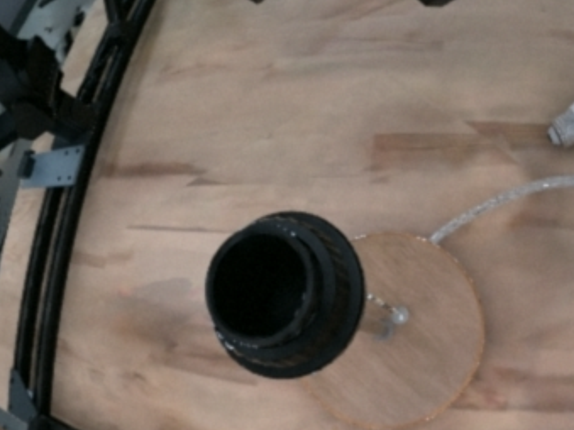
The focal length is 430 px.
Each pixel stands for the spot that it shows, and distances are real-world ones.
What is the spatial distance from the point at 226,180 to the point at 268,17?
0.686 feet

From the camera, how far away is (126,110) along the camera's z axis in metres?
0.522

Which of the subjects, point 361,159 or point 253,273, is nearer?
point 253,273

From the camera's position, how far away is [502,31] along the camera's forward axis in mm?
347

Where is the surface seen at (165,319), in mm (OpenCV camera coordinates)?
(-120, 99, 396)

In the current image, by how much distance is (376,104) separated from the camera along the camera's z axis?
1.228 ft

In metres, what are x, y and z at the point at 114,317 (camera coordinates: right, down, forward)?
(-0.187, 0.106, 0.425)

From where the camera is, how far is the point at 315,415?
310 millimetres

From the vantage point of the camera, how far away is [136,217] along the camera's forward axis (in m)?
0.453

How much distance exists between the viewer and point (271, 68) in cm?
44.0

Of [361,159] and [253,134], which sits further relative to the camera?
[253,134]

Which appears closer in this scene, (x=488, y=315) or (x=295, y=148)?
(x=488, y=315)

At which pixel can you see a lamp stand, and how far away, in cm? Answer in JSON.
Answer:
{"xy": [417, 347], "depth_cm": 26.5}

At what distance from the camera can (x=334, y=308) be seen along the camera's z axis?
0.117 meters

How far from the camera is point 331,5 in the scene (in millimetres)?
438

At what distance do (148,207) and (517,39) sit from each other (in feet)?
1.349

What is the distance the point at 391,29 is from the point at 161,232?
1.023 ft

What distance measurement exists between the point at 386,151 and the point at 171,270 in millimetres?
233
